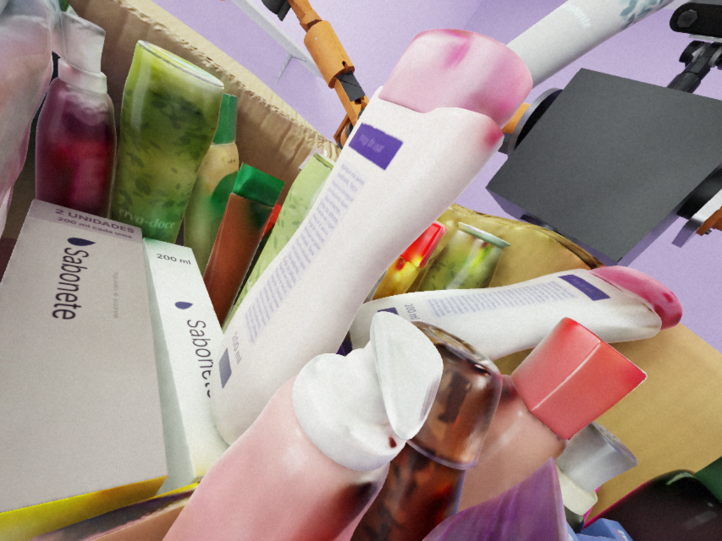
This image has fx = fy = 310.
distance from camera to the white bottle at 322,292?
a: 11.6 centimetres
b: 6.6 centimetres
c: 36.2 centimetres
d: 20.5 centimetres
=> a: 11.6 centimetres
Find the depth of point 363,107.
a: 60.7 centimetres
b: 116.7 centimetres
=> a: 60.7 centimetres
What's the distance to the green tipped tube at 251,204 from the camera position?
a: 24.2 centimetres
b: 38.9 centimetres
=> a: 24.2 centimetres
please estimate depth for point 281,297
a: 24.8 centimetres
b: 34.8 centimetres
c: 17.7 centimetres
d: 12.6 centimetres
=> d: 12.6 centimetres
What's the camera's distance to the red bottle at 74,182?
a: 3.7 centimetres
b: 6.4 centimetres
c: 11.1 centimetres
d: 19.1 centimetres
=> d: 19.1 centimetres
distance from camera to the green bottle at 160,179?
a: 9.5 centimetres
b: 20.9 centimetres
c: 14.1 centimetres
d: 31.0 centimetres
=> b: 20.9 centimetres
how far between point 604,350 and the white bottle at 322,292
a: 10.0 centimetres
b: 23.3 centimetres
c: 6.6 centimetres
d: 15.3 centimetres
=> a: 10.0 centimetres
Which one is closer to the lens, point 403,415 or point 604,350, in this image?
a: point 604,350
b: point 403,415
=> b: point 403,415
